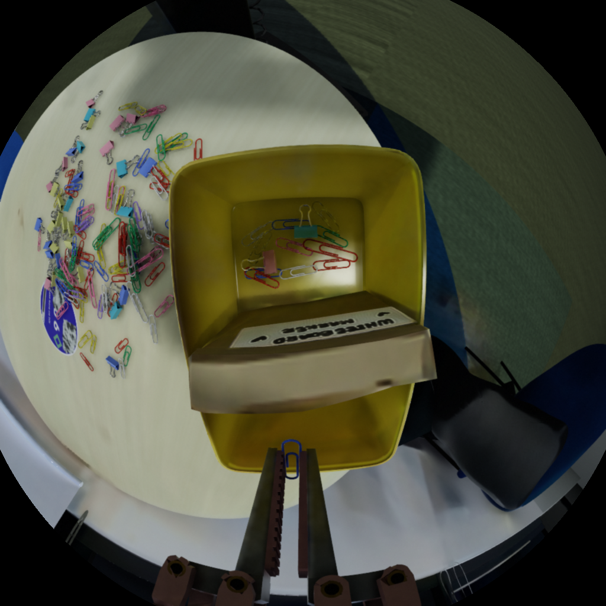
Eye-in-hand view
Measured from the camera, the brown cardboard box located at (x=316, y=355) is 10.1 cm away.
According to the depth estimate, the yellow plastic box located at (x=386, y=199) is 13.9 cm from the camera.
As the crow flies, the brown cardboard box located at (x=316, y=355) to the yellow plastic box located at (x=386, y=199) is 11.3 cm.
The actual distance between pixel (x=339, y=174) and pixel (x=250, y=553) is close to 18.7 cm.
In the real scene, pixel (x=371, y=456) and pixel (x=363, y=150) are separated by 20.1 cm, point to point.
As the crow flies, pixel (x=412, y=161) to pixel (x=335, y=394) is 12.0 cm.
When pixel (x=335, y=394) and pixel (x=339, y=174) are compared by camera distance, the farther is pixel (x=339, y=174).
